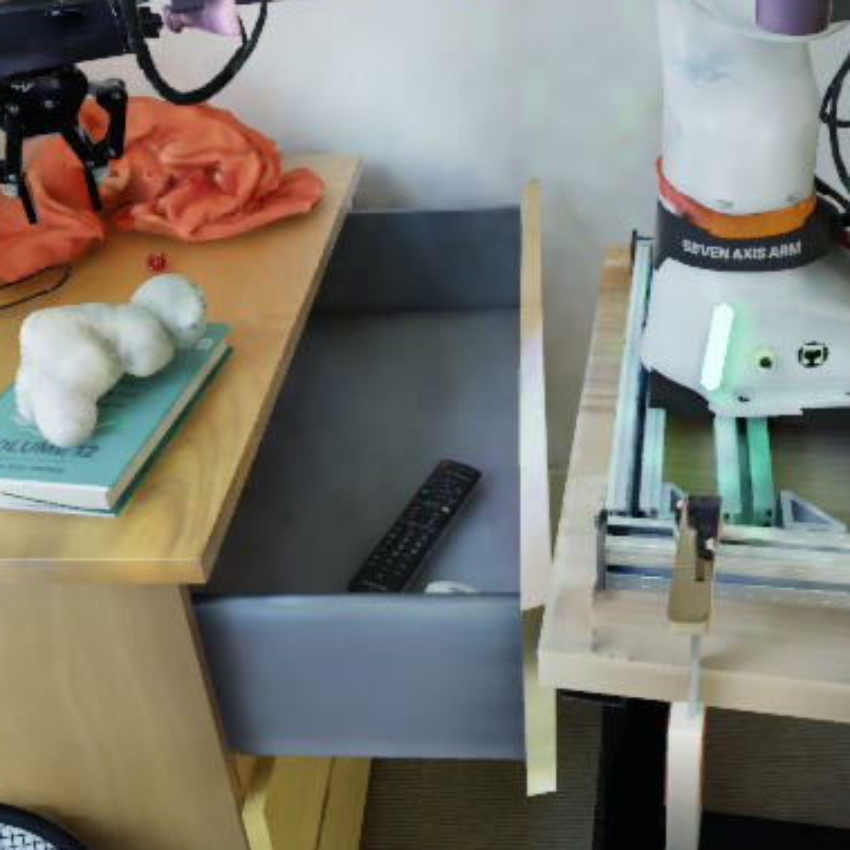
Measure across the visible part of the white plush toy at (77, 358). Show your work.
Real size ≈ 17.0 cm
Endpoints: (18, 413), (172, 273)
Apparent size = √((172 - 18)² + (413 - 273)²) = 208 px
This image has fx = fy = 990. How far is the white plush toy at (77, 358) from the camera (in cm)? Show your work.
Distance from the camera = focal length × real size / apparent size = 990 × 17.0 / 208 = 80.9 cm
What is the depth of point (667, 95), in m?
0.731
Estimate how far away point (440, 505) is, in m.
1.022
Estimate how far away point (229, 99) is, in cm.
142.4
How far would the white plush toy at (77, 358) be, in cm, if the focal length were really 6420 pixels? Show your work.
Distance from the camera = focal length × real size / apparent size = 6420 × 17.0 / 208 = 524.7 cm
